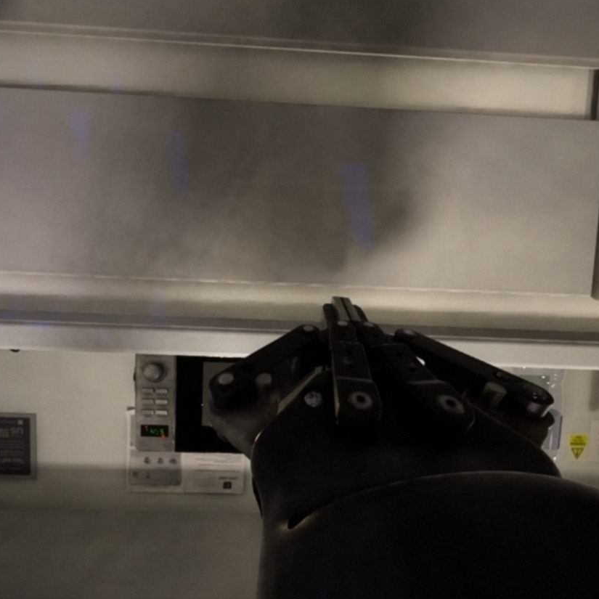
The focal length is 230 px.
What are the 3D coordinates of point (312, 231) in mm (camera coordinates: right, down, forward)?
(10, -54, 210)

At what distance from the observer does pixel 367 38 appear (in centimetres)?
21.7

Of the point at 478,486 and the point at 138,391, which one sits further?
the point at 138,391

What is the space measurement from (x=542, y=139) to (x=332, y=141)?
0.598 ft

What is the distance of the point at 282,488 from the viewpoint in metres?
0.049

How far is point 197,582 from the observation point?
503mm

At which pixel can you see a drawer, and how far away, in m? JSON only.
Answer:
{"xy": [484, 186], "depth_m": 0.220}

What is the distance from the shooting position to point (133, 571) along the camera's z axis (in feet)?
1.697

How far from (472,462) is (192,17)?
1.096 ft

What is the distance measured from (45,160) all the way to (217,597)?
0.882 m

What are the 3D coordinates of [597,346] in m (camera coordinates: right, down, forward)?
(0.258, 0.045, 0.208)

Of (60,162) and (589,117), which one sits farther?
(589,117)

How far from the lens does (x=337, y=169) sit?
0.703 feet

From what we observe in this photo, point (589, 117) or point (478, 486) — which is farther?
point (589, 117)

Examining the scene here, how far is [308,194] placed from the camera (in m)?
0.212

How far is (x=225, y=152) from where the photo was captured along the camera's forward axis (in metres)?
0.210

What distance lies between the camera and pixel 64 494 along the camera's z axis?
2.259 ft

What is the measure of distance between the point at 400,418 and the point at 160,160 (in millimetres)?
254
